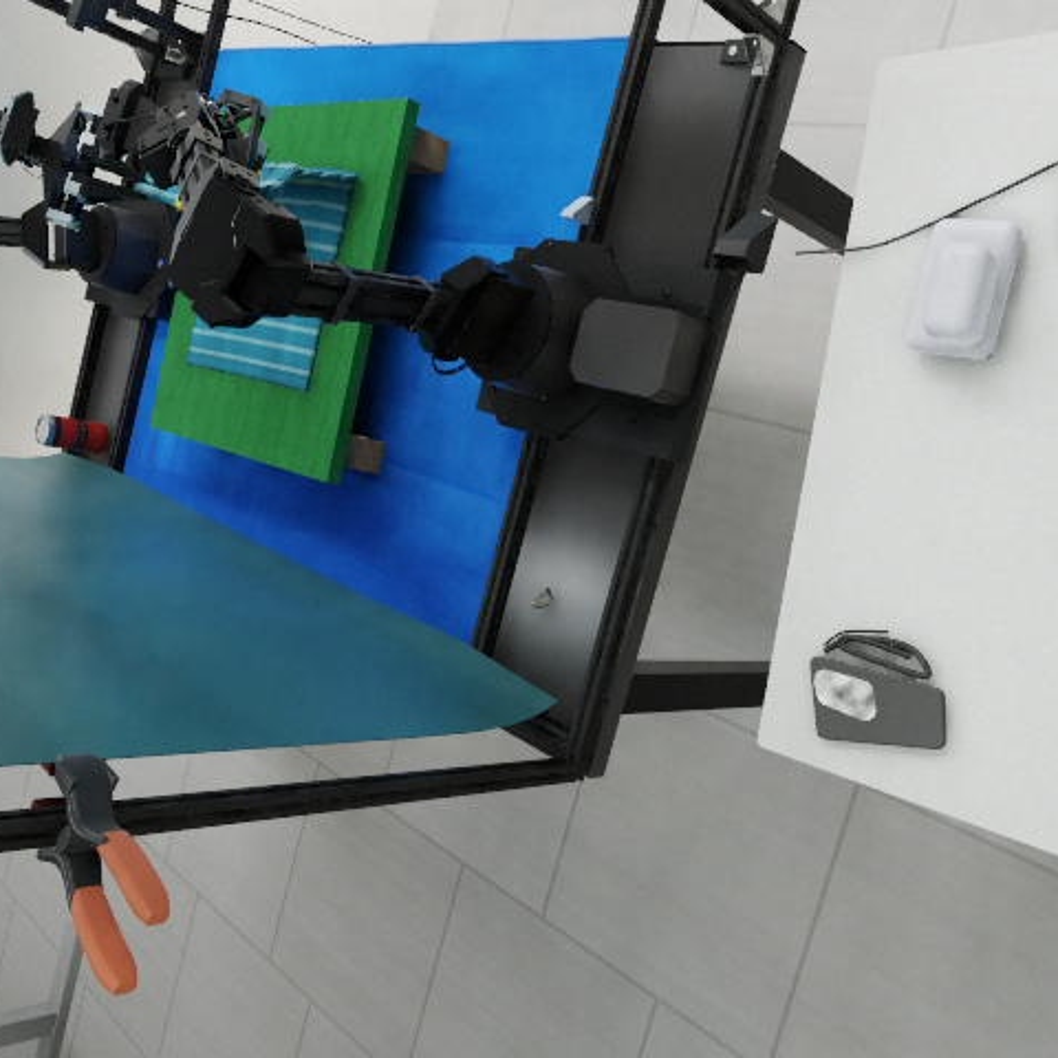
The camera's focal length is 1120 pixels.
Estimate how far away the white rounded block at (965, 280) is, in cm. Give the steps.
True size ≈ 11.1 cm
Edges: (947, 354), (981, 220)
Size in the image = √((981 - 947)² + (354 - 220)²) = 138 px
Depth = focal length × true size / size in the image = 1120 × 11.1 / 138 = 90.1 cm
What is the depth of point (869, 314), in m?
1.017
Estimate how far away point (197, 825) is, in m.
0.827
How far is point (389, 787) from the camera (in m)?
0.961
